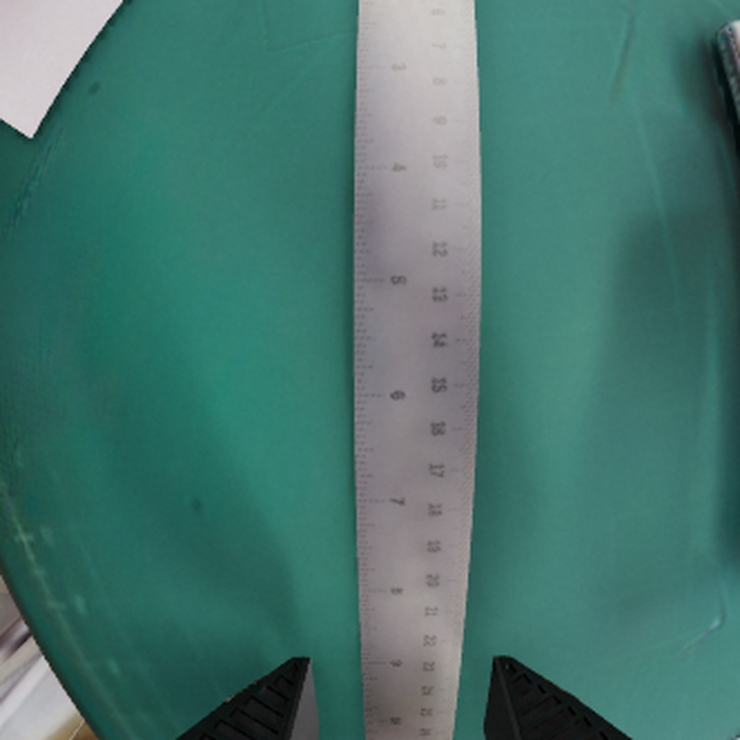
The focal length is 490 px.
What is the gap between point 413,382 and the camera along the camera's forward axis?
0.109 m

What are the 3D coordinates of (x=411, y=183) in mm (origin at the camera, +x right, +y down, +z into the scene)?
(9, -41, 103)

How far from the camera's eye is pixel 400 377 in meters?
0.109

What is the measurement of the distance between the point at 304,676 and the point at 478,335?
8.6 cm

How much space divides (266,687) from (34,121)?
158mm

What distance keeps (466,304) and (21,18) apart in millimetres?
163

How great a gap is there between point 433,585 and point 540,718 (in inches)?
1.76

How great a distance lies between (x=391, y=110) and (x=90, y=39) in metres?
0.090

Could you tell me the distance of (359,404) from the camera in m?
0.110

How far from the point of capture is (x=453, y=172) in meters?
0.102

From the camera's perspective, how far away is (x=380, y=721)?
0.124m

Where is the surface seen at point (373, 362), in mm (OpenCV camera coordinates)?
(1, -2, 109)

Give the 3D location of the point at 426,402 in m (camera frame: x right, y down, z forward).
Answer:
(0.013, 0.007, 0.109)

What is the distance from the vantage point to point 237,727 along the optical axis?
0.078 m

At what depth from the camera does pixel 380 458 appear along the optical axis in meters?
0.112

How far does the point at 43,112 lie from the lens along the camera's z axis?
0.343 feet

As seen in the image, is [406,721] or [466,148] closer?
[466,148]

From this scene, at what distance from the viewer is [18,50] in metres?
0.102
